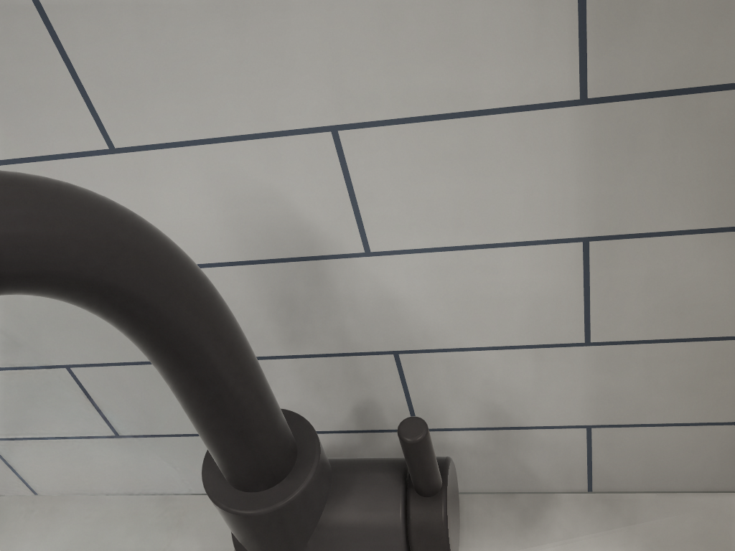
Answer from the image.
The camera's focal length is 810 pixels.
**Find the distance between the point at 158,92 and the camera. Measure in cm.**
Estimated at 16.5 centimeters.

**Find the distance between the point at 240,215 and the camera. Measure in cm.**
Estimated at 18.7 centimeters.

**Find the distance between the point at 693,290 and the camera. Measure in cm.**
Estimated at 18.8 centimeters.

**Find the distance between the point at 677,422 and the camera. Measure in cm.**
Estimated at 22.6 centimeters.

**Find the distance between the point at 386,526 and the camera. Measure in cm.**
Estimated at 21.0 centimeters.

